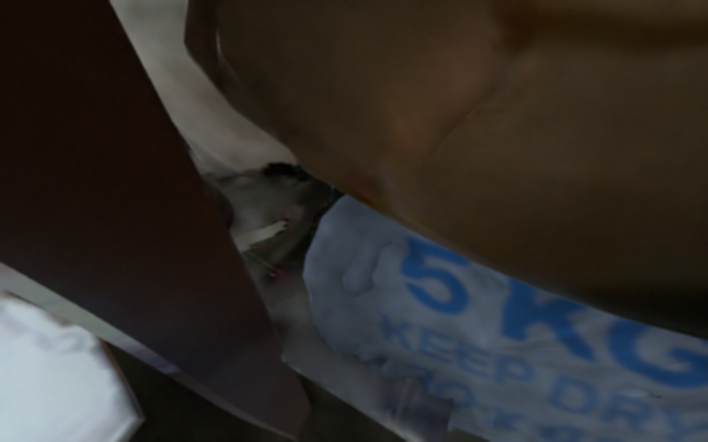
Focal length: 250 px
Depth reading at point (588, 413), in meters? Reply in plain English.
0.110m or so.

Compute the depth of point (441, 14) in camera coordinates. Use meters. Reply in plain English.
Roughly 0.043m from the viewpoint.

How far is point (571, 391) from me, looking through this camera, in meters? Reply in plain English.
0.108m.

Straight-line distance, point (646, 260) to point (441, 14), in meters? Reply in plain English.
It comes to 0.056m.

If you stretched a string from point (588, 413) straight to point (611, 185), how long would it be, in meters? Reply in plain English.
Approximately 0.130m.

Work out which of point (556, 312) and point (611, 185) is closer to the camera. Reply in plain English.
Point (611, 185) is closer.

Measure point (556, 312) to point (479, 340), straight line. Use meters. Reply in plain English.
About 0.032m, straight-line.

